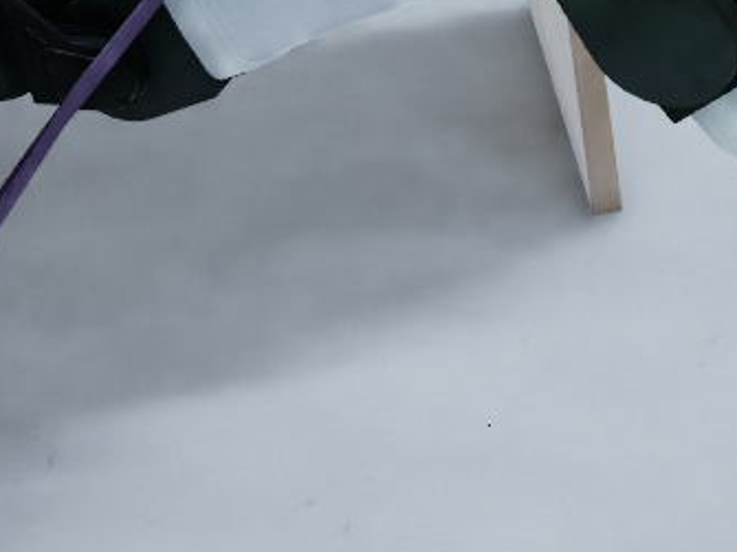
What distance separates the surface at (298,546) from the camera?
approx. 2.37 m

How far from the camera would you say the surface at (476,62) is?
approx. 2.68 m

If I'm looking through this camera, how far away is the surface at (623,40)?
approx. 2.06 m

How far apart are the surface at (298,238) and the surface at (436,192) in real space, point to point?
approx. 0.07 m

Is the surface at (298,238) less than 2 m away from where the picture was taken?
nope

Estimate the camera's range to the surface at (447,267).
approx. 2.53 m

